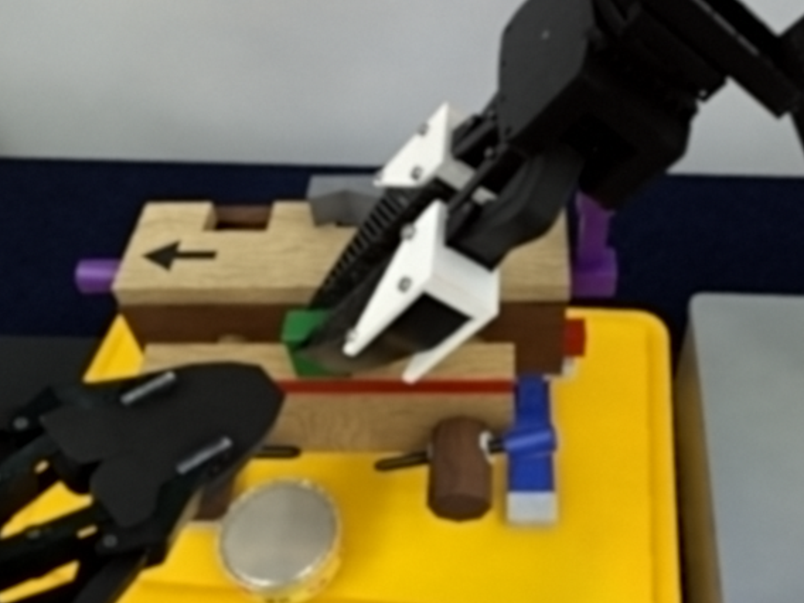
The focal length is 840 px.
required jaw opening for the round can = 7.4cm.
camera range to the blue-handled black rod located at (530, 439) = 44.8cm.
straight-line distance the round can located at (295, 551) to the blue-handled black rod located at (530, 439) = 17.6cm.
